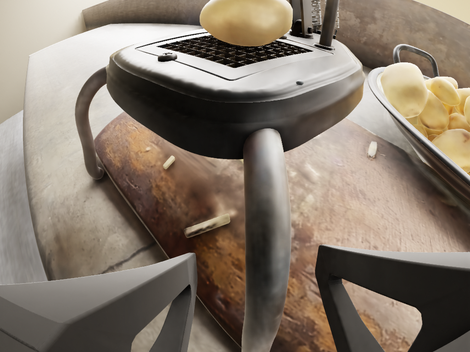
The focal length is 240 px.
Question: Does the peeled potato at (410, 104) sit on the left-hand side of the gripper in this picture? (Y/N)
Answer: N

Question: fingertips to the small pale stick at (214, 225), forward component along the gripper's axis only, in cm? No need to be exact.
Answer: Around 10 centimetres

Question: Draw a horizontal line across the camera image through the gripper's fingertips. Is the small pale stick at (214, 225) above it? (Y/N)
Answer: Y

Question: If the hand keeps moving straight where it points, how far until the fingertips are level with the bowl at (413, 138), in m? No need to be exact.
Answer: Around 0.16 metres

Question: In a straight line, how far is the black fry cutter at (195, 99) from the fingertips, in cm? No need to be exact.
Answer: Around 7 centimetres

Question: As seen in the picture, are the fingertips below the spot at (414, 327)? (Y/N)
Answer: N

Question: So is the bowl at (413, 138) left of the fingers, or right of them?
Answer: Right

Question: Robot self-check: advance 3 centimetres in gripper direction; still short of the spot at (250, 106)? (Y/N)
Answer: N

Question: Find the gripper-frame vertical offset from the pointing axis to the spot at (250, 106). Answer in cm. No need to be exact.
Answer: Up: 6 centimetres

